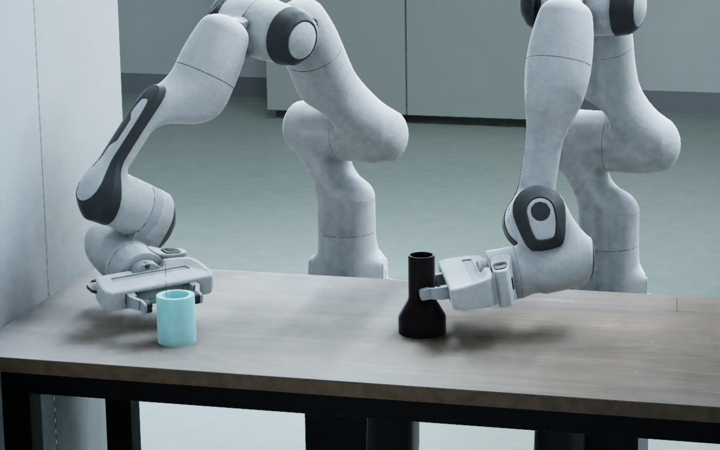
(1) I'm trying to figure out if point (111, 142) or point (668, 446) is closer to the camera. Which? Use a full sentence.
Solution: From the camera's viewpoint, the closer of point (111, 142) and point (668, 446) is point (111, 142).
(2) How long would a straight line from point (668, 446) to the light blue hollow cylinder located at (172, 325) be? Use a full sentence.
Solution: In the real scene, point (668, 446) and the light blue hollow cylinder located at (172, 325) are separated by 2.02 m, point to point.
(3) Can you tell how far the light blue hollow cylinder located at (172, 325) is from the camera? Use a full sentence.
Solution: The z-distance from the camera to the light blue hollow cylinder located at (172, 325) is 3.63 m.
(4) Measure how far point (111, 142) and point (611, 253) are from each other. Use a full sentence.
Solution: In the real scene, point (111, 142) and point (611, 253) are separated by 0.93 m, point to point.
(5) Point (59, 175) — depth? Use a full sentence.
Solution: Seen from the camera, point (59, 175) lies at a depth of 3.98 m.
